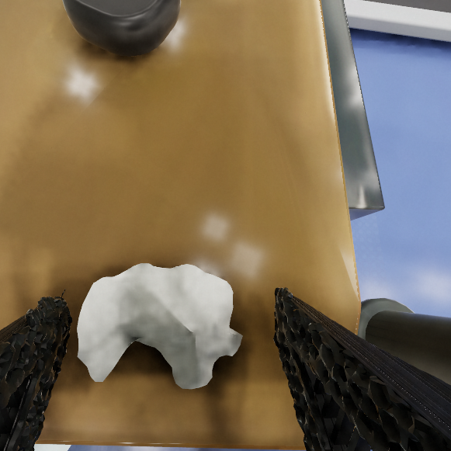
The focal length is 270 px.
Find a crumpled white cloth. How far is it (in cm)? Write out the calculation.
Location: (151, 310)
Opposite edges: (79, 317), (233, 330)
Size in the image = sqrt((233 - 79)^2 + (330 - 317)^2) = 155 px
Actual size ≈ 5.2 cm
Distance from the camera = focal length * actual size / size in the image = 270 * 5.2 / 155 = 9.1 cm
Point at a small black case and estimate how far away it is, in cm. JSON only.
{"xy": [136, 15], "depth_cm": 12.4}
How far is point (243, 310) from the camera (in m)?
0.107
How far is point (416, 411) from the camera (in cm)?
4.1
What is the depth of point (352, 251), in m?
0.116
